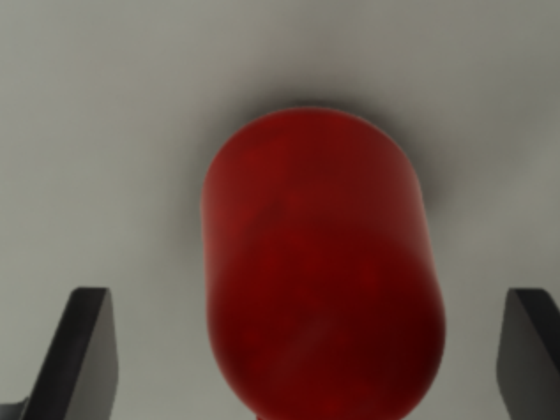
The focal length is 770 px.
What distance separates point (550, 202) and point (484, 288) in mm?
27

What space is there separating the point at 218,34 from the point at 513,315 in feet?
0.25

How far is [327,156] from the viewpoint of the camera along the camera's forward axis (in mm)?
139

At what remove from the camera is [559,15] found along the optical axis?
14.9cm

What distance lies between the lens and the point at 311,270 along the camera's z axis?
11.7 cm

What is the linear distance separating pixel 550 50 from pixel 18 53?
0.350ft

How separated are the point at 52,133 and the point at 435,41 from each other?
0.270 feet

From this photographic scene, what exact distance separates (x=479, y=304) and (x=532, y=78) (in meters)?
0.06

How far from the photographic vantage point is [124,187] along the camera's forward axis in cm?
17.2

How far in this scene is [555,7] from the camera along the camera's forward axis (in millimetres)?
149

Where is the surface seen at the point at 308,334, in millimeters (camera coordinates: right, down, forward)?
(4, 18, 115)

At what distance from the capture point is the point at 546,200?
0.17 meters

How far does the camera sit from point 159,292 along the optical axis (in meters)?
0.19

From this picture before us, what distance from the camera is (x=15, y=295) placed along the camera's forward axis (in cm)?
19.0

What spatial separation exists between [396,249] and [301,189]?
0.02 metres

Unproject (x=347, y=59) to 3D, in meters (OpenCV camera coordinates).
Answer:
(0.014, -0.030, 0.154)

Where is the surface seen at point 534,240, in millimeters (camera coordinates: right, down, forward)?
(59, 7, 181)

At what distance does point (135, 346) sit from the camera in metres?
0.20
